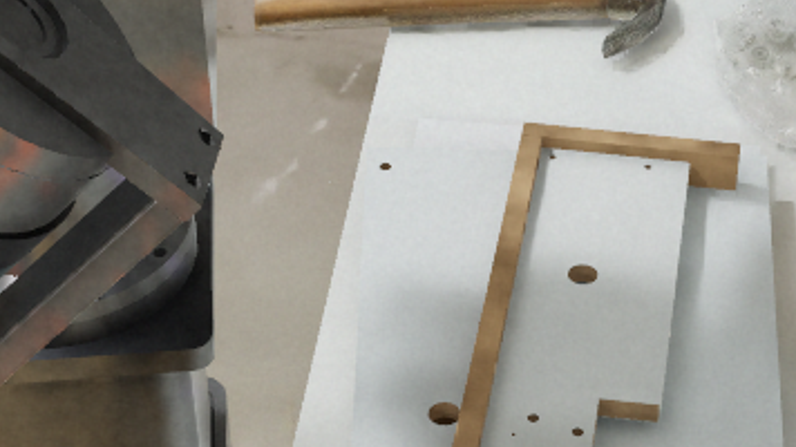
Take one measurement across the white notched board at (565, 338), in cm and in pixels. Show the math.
Real span ≈ 11.0 cm
Edges: (481, 320), (666, 361)
Span in the image = √((666 − 481)² + (361 − 320)²) = 189 px
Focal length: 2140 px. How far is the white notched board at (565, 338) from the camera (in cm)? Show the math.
Depth = focal length × real span / span in the image = 2140 × 11.0 / 189 = 124.6 cm
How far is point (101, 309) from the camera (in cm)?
99.2
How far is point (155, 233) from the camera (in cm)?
52.9
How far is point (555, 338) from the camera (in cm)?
125.1
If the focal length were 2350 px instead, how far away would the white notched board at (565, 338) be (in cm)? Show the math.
Depth = focal length × real span / span in the image = 2350 × 11.0 / 189 = 136.8 cm
